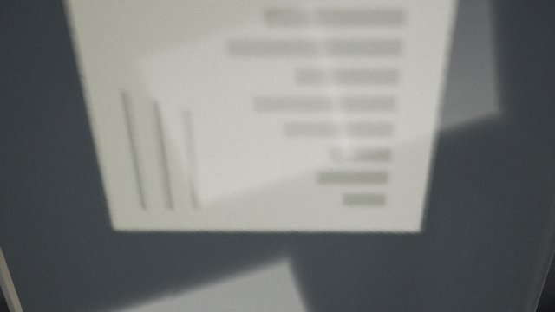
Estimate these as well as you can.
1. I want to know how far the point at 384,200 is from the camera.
0.068 metres.
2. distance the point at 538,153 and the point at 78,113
0.052 metres.
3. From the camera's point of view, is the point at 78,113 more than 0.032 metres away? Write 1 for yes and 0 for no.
1
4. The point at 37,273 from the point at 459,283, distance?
0.056 metres.
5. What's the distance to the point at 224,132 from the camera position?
0.064 metres.
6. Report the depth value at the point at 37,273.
0.075 metres.
